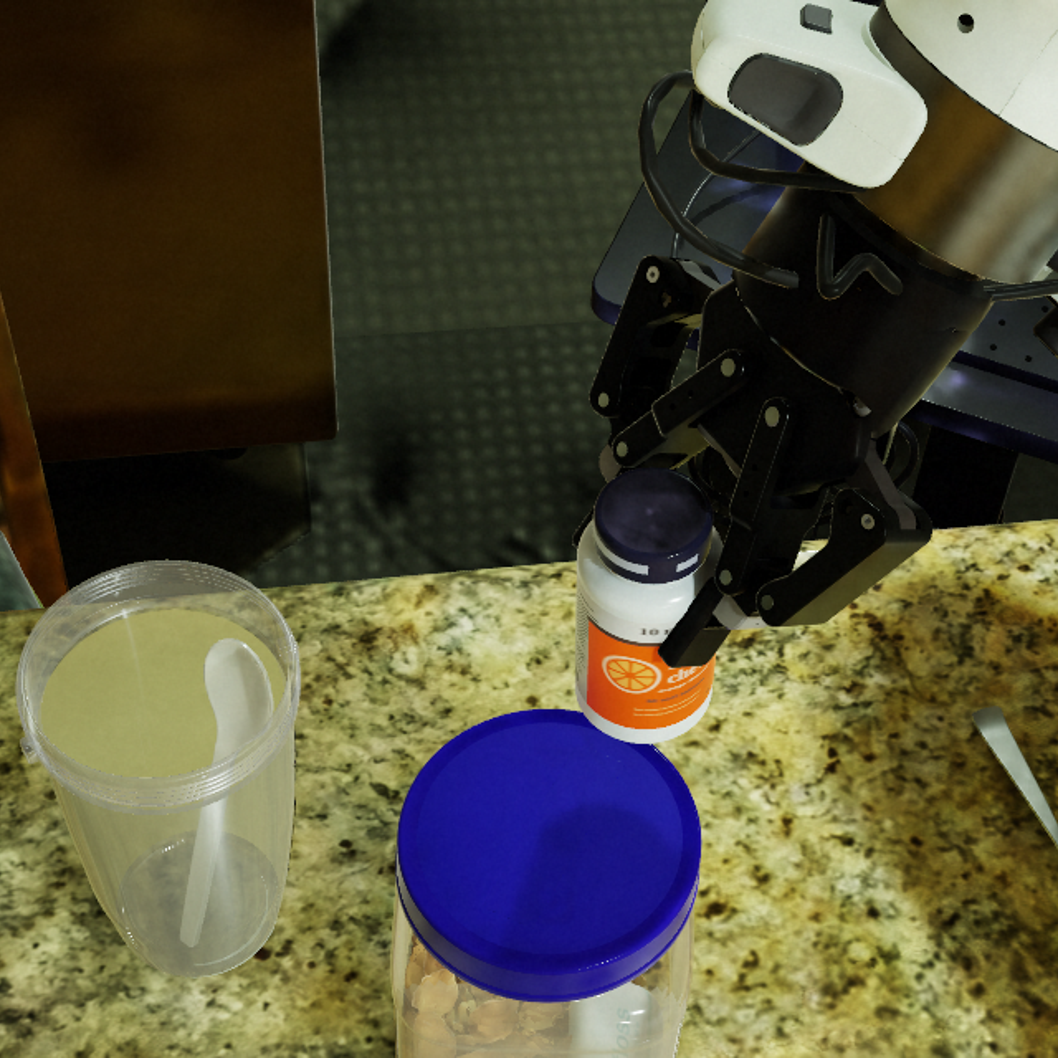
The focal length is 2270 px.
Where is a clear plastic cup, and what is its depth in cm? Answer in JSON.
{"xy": [184, 908], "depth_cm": 90.5}
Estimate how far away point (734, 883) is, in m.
1.04
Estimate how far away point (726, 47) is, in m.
0.66
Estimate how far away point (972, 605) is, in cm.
115.1
